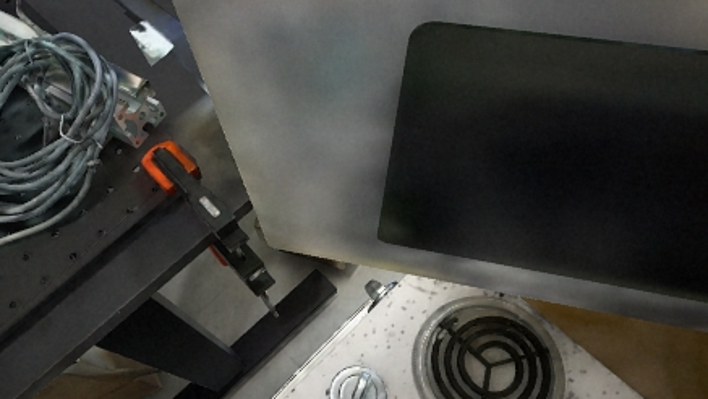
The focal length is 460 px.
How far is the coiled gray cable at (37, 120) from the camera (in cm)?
34.2
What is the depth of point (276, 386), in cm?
97.4
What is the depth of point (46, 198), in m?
0.334
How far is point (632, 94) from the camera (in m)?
0.093
